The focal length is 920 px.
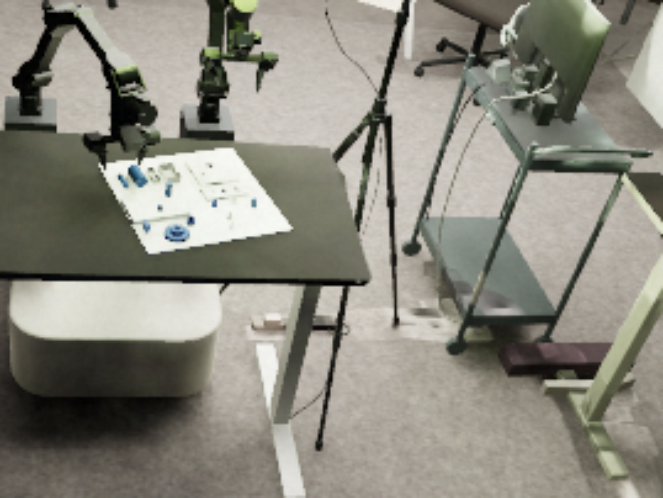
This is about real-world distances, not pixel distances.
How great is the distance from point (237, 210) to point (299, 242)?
18.4 centimetres

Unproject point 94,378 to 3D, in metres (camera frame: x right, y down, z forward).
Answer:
(-0.728, 0.398, 2.783)

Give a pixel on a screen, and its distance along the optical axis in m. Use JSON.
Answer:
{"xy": [560, 43], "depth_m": 3.003}

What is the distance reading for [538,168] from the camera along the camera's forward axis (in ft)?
9.520

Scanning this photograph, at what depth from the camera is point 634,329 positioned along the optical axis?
2.953 meters

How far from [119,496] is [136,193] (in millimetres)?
918

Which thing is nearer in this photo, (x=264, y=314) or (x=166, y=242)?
(x=166, y=242)

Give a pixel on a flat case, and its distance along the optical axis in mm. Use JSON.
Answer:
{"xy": [536, 356], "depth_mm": 3363}

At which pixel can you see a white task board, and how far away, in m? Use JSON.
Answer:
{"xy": [227, 176], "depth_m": 2.437}

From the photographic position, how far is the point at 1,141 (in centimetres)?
239.1

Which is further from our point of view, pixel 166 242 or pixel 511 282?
pixel 511 282

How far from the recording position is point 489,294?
3381 millimetres

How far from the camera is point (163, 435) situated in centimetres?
282.4

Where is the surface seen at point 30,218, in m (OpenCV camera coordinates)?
(-0.719, -0.074, 2.167)

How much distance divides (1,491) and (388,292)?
1647 millimetres

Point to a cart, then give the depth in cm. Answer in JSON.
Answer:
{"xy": [504, 284], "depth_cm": 344.5}

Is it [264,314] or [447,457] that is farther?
[264,314]

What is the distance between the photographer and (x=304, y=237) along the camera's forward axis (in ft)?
7.589

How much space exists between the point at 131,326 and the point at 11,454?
1.692 feet

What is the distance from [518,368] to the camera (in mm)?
3322

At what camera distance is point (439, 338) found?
11.272ft
